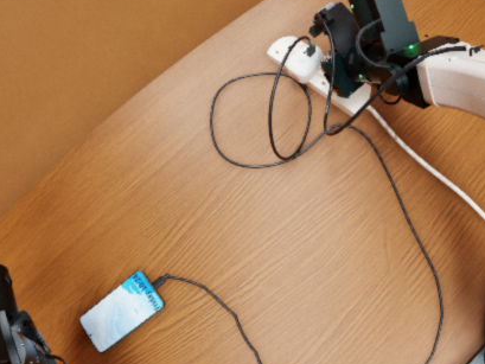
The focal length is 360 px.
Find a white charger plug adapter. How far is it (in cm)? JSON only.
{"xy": [304, 74], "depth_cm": 58.3}
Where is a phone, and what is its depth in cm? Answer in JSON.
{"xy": [131, 295], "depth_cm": 51.6}
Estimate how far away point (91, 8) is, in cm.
48.8
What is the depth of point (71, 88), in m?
0.563
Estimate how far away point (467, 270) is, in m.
0.467
